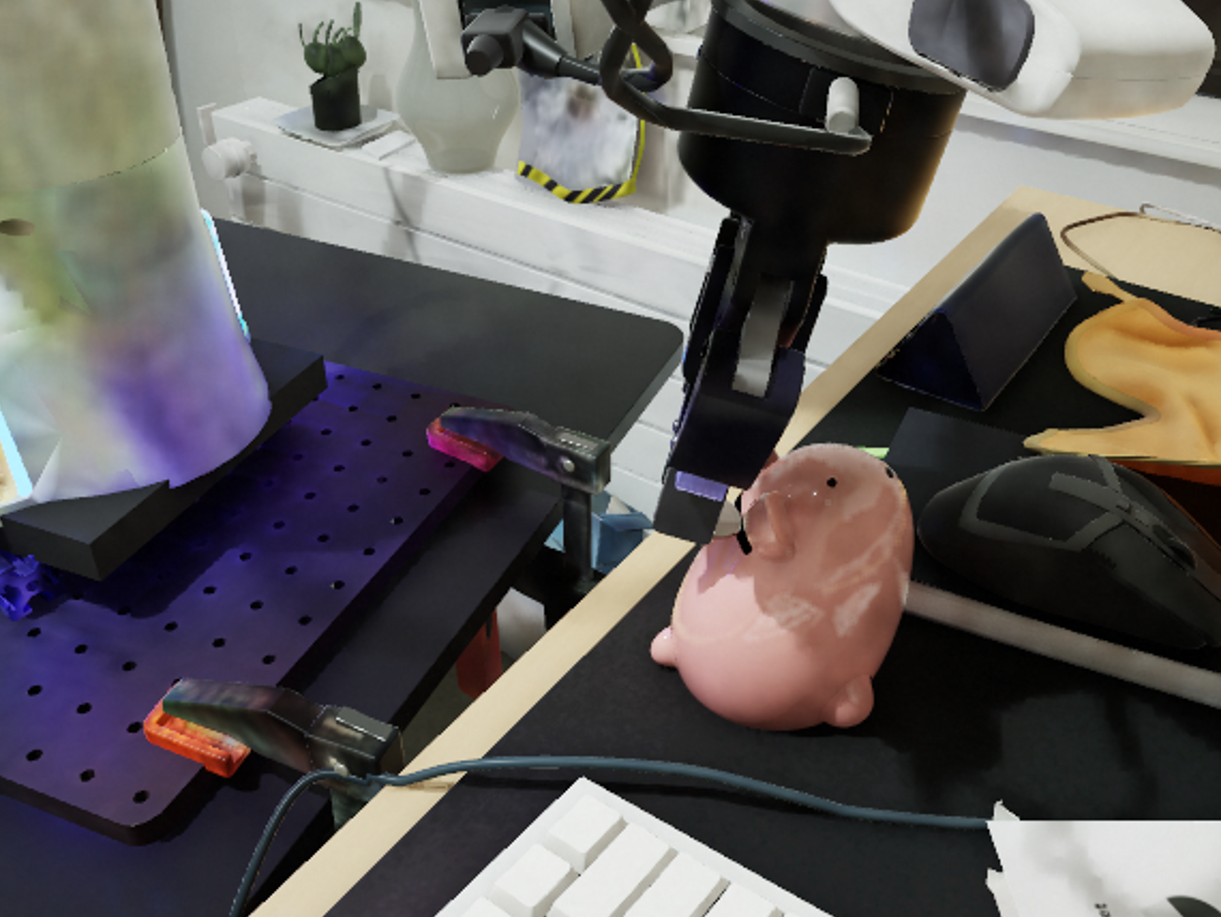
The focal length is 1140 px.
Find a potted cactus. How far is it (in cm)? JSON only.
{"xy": [339, 86], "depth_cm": 138.6}
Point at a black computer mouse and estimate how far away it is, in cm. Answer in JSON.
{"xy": [1050, 553], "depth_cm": 44.9}
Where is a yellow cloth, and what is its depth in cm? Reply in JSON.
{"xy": [1138, 354], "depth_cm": 66.5}
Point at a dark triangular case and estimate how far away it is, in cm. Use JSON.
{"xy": [1003, 318], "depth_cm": 65.0}
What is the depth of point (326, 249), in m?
0.834
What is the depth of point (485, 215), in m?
1.284
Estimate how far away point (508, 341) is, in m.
0.732
